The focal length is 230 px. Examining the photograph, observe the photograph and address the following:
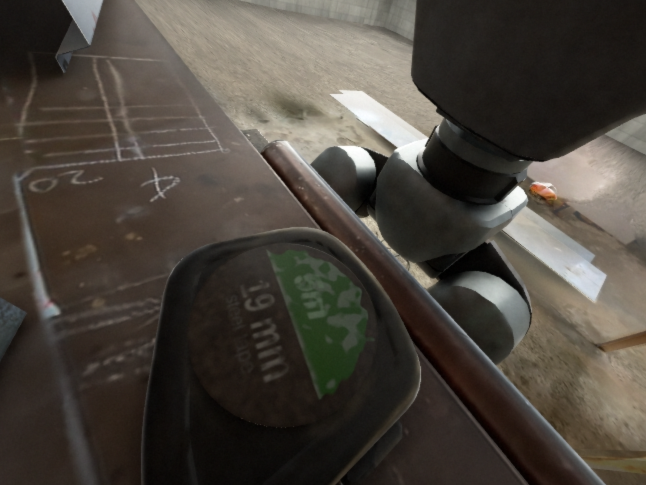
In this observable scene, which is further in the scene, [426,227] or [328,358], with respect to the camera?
[426,227]

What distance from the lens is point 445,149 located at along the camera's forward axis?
0.698 feet

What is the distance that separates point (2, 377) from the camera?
0.228 feet

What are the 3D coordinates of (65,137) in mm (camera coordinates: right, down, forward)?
(-163, -65, 149)

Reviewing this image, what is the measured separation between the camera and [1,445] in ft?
0.20

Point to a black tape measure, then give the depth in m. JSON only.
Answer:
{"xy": [266, 438], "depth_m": 0.046}

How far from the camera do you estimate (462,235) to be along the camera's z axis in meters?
0.22

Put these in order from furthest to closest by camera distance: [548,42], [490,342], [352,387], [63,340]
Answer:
1. [490,342]
2. [548,42]
3. [63,340]
4. [352,387]

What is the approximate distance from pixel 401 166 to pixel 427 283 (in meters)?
1.04

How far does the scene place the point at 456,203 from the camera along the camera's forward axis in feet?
0.71

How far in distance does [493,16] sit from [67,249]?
0.24 m

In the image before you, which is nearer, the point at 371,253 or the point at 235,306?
the point at 235,306

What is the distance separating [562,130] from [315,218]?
0.15 m

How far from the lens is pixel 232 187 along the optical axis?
0.498 ft

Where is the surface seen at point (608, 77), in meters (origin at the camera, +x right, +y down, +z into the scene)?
(0.127, -0.073, 0.112)

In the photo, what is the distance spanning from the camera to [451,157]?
0.686 feet

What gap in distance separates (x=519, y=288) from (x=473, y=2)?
0.23 meters

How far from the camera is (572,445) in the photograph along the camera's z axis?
0.79 m
